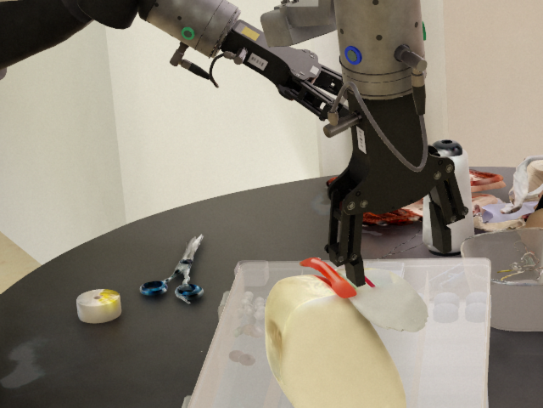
Q: How far into the scene is the scissors at (187, 254), counting from the camera? Reply in plain English.
A: That's 1.92 metres.
Q: Can you tell how far the white fabric scrap at (521, 184) is from the camera? Reply in plain English.
A: It's roughly 1.85 metres from the lens.
Q: Estimate the distance between the camera and the surface at (98, 2). Reply in plain English.
A: The depth is 1.85 metres.
Q: I want to know how far the surface at (313, 284) is from the camera. Reply in plain English.
A: It's roughly 1.45 metres from the lens.
Q: More than 4 metres between the camera and the surface at (58, 22)? Reply YES or NO.
A: NO.
